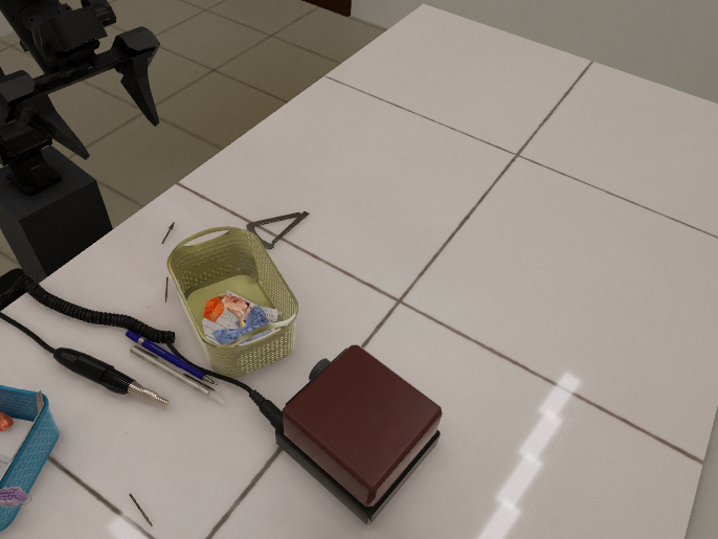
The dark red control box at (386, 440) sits 64.4cm from the camera.
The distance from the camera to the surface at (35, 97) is 60.0cm.
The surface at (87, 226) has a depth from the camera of 107.0cm.
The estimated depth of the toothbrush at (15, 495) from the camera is 57.2cm.
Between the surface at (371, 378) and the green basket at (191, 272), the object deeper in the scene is the green basket at (191, 272).
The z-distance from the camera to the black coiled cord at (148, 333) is 80.7cm.
